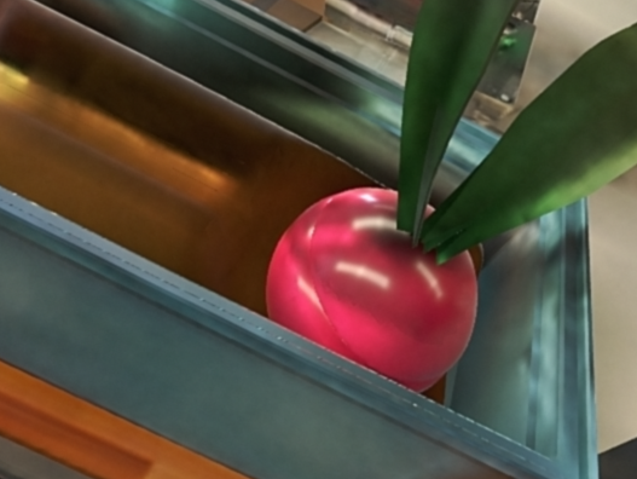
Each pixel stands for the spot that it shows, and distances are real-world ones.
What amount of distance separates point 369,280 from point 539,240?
6.9cm

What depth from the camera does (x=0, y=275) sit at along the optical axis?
0.13 metres

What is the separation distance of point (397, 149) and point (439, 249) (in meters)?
0.06

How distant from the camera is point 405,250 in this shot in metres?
0.11

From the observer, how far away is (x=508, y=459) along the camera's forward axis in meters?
0.09

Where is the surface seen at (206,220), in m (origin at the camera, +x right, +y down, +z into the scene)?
(-0.029, -0.005, 0.136)

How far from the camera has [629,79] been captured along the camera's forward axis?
67 millimetres

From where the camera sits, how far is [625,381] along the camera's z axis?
3.473ft

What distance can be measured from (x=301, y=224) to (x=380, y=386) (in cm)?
4.4

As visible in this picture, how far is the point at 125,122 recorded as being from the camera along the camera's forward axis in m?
0.14

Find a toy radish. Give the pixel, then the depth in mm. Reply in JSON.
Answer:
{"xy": [343, 273], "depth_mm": 105}

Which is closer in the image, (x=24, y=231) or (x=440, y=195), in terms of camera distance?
(x=24, y=231)

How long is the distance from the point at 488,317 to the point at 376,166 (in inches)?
2.37

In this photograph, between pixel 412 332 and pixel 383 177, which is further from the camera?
pixel 383 177

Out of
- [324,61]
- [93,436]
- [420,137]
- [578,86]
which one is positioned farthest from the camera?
[93,436]

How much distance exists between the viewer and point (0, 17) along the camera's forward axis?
153 mm

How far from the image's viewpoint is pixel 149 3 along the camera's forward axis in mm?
155

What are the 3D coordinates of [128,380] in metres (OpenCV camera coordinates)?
(-0.053, 0.040, 0.151)
